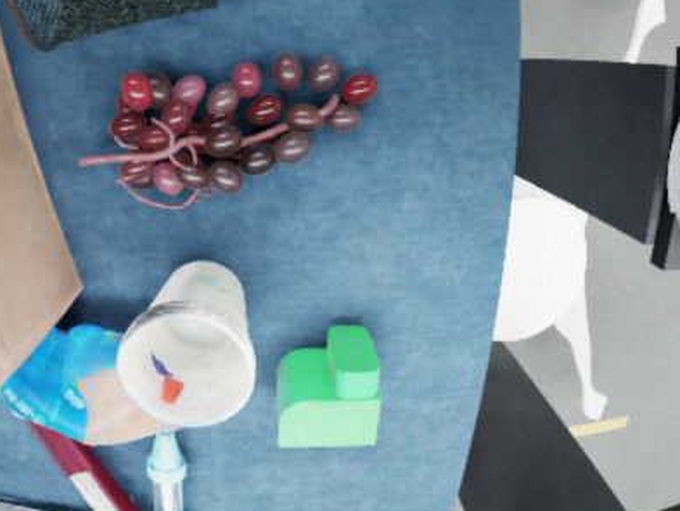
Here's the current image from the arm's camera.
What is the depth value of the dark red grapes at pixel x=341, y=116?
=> 29.4 centimetres
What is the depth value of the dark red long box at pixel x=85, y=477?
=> 35.4 centimetres
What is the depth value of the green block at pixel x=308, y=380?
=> 32.7 centimetres
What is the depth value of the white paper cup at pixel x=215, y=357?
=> 32.0 centimetres
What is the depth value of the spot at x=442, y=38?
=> 30.2 centimetres
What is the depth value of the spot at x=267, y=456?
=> 39.7 centimetres
